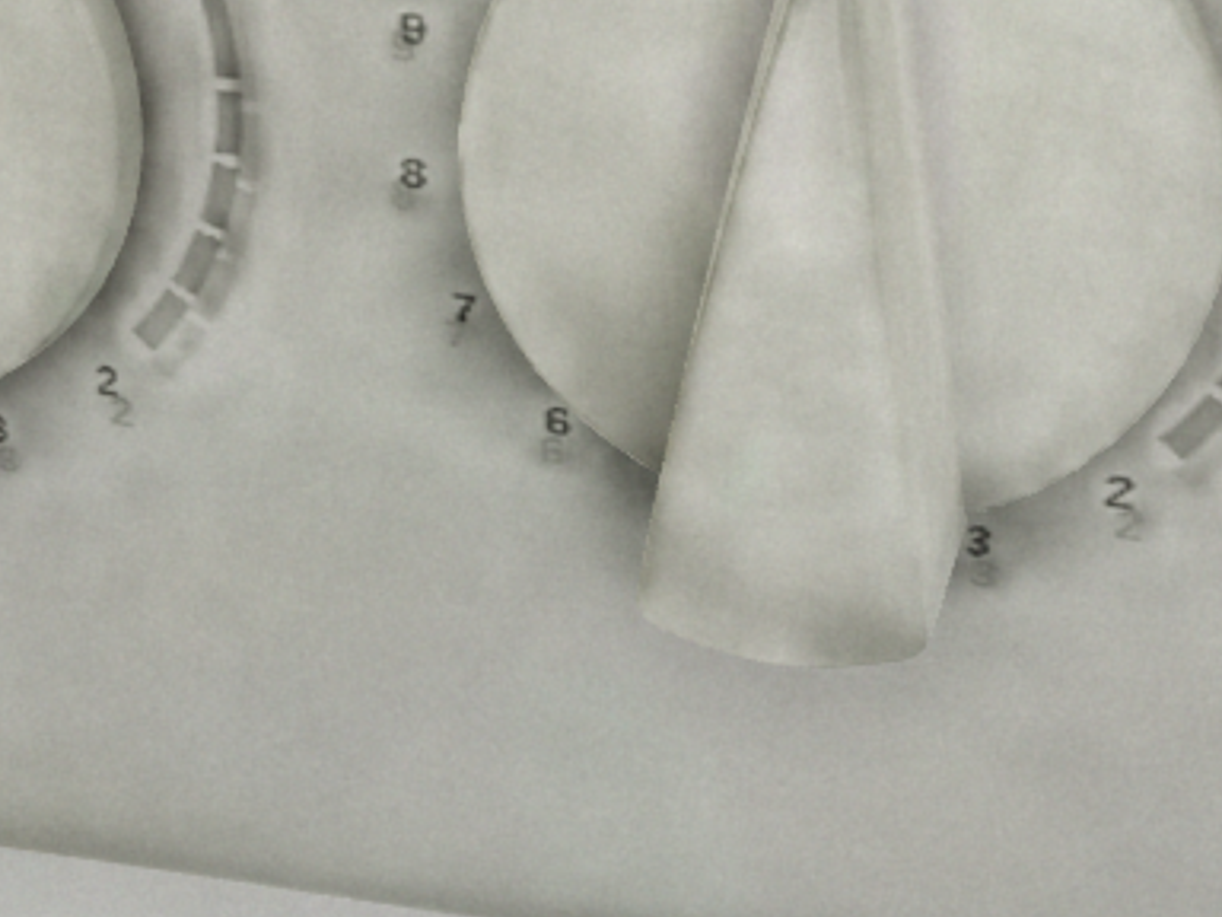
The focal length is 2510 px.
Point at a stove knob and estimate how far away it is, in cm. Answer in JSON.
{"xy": [889, 297], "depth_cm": 14.2}
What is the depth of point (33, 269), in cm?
17.4
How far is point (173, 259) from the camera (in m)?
0.179
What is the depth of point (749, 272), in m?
0.141
